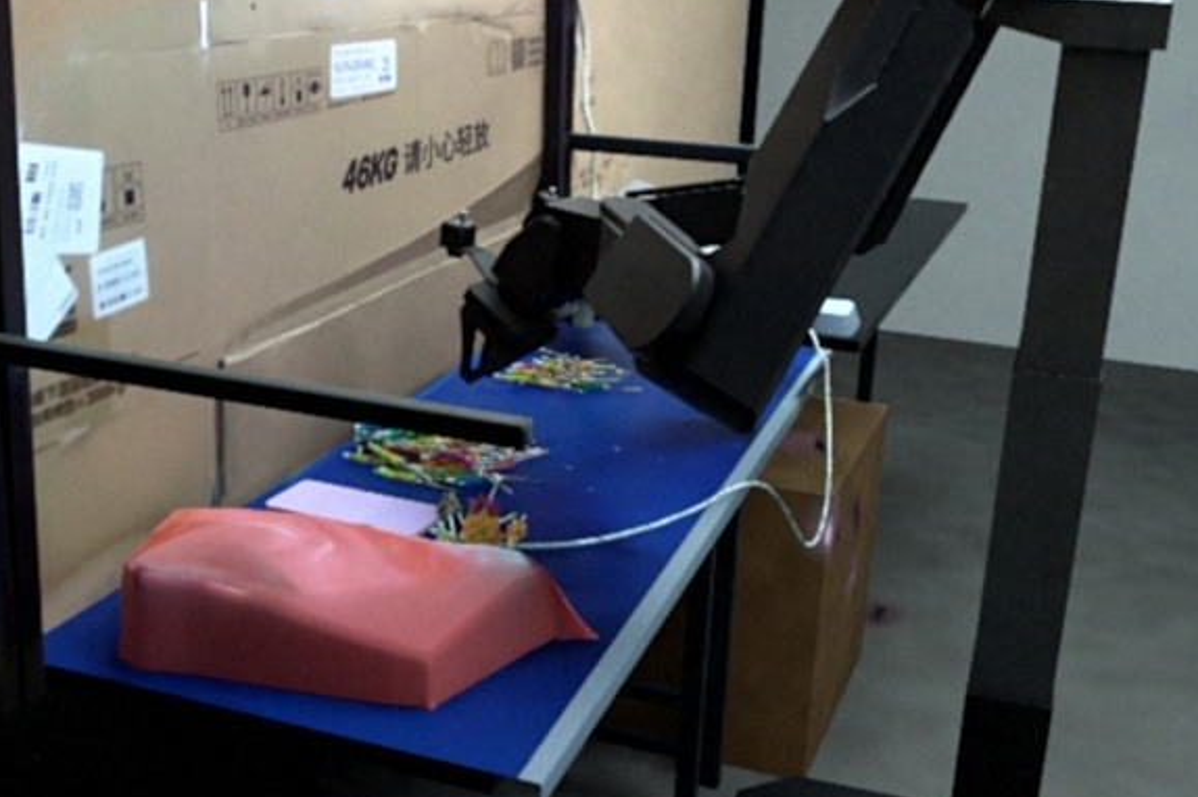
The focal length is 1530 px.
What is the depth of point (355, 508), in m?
1.398
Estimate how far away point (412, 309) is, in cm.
169.7
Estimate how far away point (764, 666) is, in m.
2.346
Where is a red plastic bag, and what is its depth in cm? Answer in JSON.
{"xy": [226, 593], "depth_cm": 108.3}
